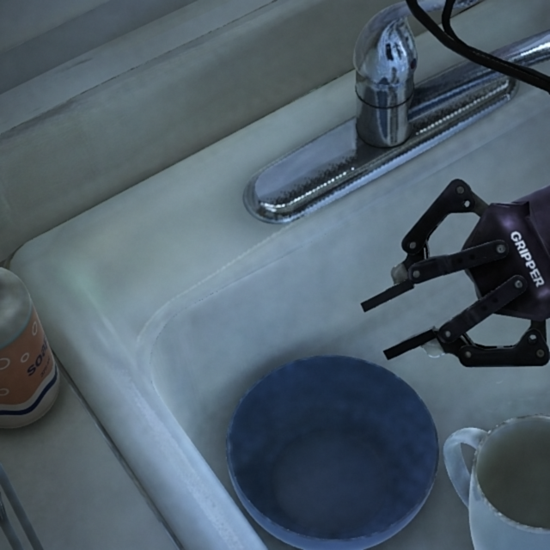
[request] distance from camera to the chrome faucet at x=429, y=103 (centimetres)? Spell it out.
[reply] one hundred two centimetres
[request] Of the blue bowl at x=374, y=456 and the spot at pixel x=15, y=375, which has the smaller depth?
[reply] the spot at pixel x=15, y=375
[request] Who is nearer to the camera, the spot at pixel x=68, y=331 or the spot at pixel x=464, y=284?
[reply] the spot at pixel x=68, y=331
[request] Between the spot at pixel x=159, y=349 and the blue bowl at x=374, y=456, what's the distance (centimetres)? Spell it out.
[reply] twenty-three centimetres
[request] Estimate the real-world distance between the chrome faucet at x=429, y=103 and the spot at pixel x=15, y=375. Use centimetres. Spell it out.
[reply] thirty-seven centimetres
